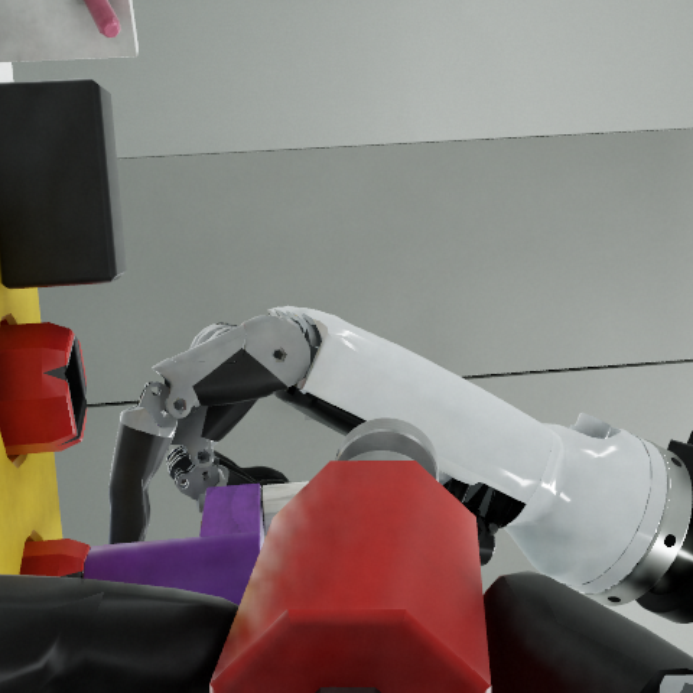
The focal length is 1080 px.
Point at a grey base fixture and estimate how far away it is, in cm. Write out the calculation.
Location: (46, 195)
Endpoints: (12, 81), (26, 288)
Apparent size = √((26 - 12)² + (288 - 81)²) = 207 px
Real size ≈ 3.5 cm
Distance from the camera = focal length × real size / apparent size = 1080 × 3.5 / 207 = 18.3 cm
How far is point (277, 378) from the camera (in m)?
0.290
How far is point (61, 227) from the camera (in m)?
0.186
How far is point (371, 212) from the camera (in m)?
2.019
